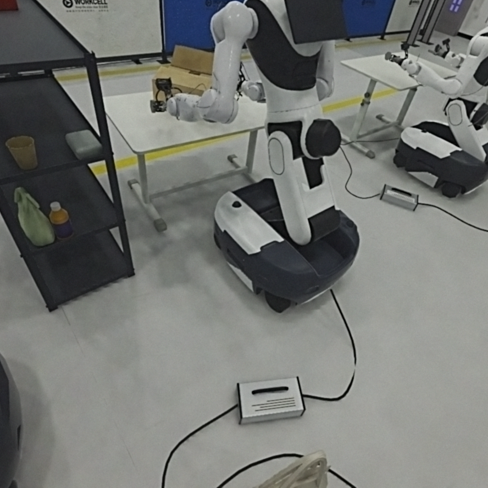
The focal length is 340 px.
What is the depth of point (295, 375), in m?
1.459
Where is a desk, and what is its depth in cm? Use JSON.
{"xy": [395, 81], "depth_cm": 259.1}
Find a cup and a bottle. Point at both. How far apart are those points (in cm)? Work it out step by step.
Cup: at (26, 148), depth ~ 109.7 cm
Bottle: at (65, 230), depth ~ 134.4 cm
Difference in the image plane ~ 28.3 cm
Depth difference = 134.4 - 109.7 = 24.7 cm
Total distance = sqrt(difference in the image plane**2 + depth difference**2) = sqrt(28.3**2 + 24.7**2) = 37.6 cm
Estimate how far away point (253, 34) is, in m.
1.214
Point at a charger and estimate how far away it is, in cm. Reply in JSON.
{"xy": [253, 405], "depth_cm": 128.5}
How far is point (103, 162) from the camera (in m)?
2.382
